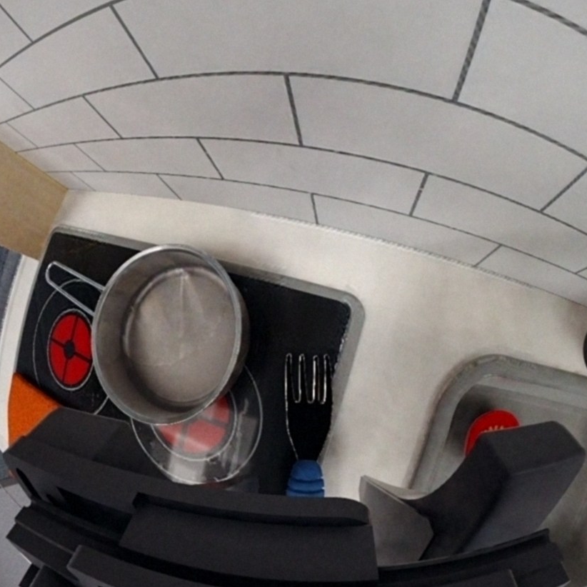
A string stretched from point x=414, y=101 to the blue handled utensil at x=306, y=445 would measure 15.7 centimetres.
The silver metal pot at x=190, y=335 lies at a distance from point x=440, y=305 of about 14.6 centimetres.
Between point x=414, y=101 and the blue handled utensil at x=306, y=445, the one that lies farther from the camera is the blue handled utensil at x=306, y=445.
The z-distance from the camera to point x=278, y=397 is 16.1 centimetres.
